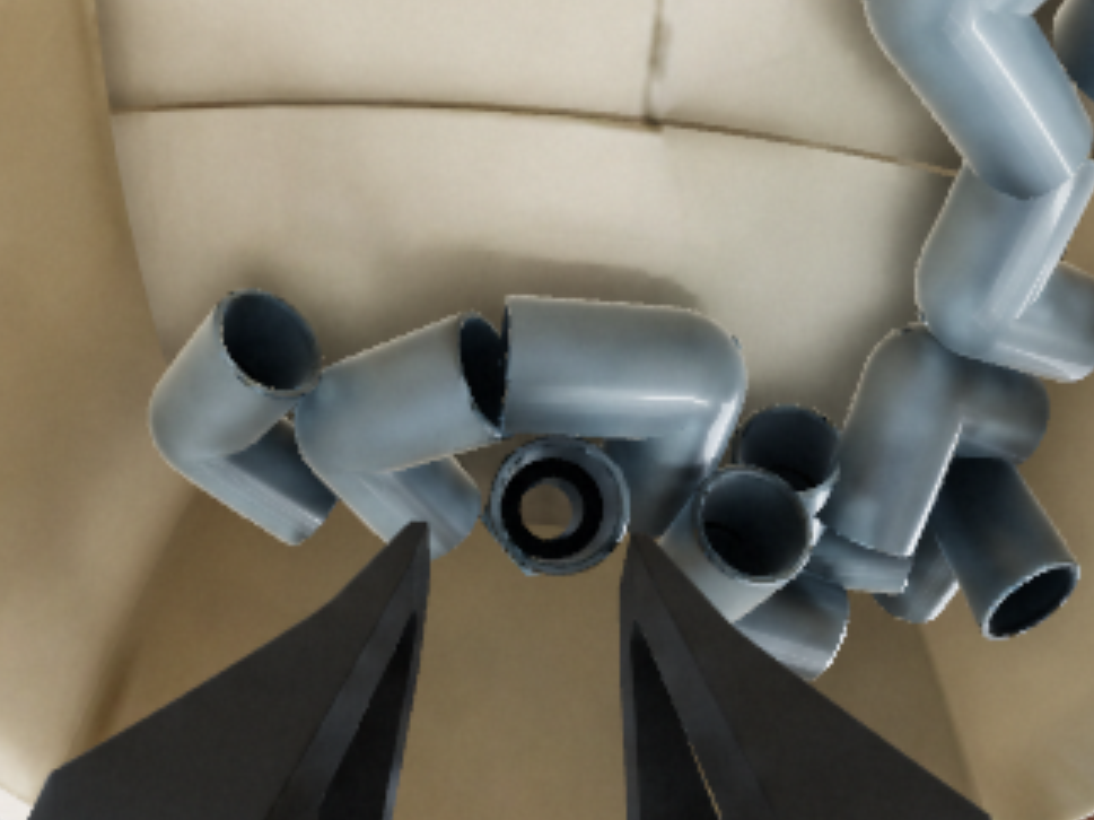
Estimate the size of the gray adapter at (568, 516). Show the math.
Actual span ≈ 2.6 cm
Edge pixels: (506, 454), (607, 555)
Apparent span = √((607 - 506)² + (555 - 454)²) = 143 px
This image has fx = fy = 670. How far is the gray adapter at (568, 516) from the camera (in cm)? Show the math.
Distance from the camera = focal length × actual span / apparent span = 670 × 2.6 / 143 = 12.2 cm
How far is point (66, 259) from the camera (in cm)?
10.6
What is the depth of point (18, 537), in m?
0.097
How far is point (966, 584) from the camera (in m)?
0.108
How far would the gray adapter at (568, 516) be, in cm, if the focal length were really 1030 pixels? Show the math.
Distance from the camera = focal length × actual span / apparent span = 1030 × 2.6 / 143 = 18.7 cm
